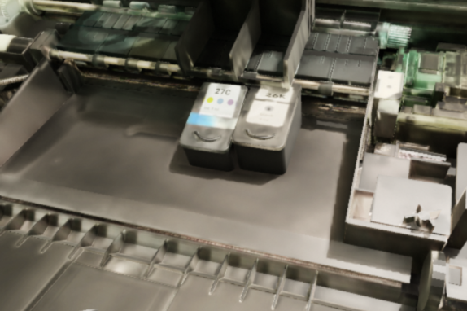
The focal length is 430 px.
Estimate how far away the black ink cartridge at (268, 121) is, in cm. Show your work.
Physical span ≈ 5.8 cm
Edge pixels: (253, 170), (280, 87)
Span in pixels = sqrt((280 - 253)^2 + (170 - 87)^2) = 87 px
Depth = focal length * physical span / span in pixels = 430 * 5.8 / 87 = 28.7 cm
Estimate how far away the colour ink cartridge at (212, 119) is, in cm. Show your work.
Physical span ≈ 5.7 cm
Edge pixels: (205, 168), (218, 83)
Span in pixels = sqrt((218 - 205)^2 + (168 - 83)^2) = 86 px
Depth = focal length * physical span / span in pixels = 430 * 5.7 / 86 = 28.5 cm
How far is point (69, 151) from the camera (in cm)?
30.4
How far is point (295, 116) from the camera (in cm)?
28.1
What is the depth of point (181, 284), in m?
0.24
